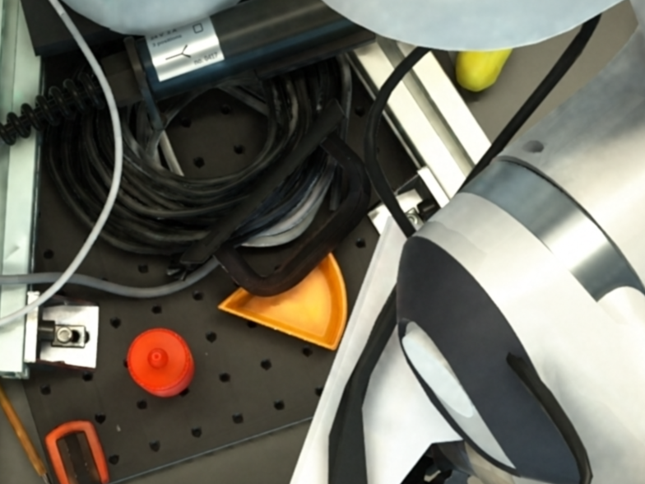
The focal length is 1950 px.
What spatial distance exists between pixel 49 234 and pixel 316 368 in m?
0.176

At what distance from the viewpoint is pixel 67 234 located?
3.762 feet

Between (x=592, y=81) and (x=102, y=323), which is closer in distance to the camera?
(x=592, y=81)

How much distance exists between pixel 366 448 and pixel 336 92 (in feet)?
1.243

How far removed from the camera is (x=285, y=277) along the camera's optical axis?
1124mm

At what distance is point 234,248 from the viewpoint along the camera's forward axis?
3.779 feet

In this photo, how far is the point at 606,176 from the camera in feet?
2.295

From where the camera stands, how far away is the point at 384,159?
116.7 cm

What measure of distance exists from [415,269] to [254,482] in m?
0.455

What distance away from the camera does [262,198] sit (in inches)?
43.14

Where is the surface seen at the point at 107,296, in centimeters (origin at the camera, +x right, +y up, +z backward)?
(-12.7, -3.2, -114.2)

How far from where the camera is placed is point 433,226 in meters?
0.717

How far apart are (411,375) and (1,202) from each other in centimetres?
38.0

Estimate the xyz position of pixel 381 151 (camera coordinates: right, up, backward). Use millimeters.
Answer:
(35, 54, -1168)

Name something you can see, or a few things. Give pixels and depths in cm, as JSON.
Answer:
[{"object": "black cylinder", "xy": [162, 58], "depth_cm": 109.8}]

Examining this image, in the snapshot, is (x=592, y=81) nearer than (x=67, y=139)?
Yes

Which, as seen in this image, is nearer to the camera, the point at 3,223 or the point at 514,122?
the point at 514,122

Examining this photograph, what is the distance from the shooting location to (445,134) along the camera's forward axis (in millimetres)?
1144
